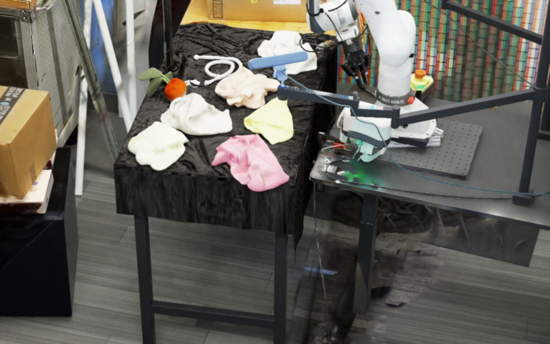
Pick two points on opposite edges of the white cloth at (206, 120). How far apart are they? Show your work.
Real size ≈ 22.4 cm
Edges: (170, 104), (229, 131)
Size in pixels = √((229 - 170)² + (131 - 104)²) = 65 px
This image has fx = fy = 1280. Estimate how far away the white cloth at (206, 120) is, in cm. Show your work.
Distance = focal length · real size / size in pixels = 1280 · 22.4 / 65 = 441.1 cm
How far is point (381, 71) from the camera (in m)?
4.29
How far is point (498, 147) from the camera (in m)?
4.42
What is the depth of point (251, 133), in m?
4.32
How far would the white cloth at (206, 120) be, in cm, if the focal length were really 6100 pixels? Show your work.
Distance = focal length · real size / size in pixels = 6100 · 22.4 / 65 = 2102.2 cm
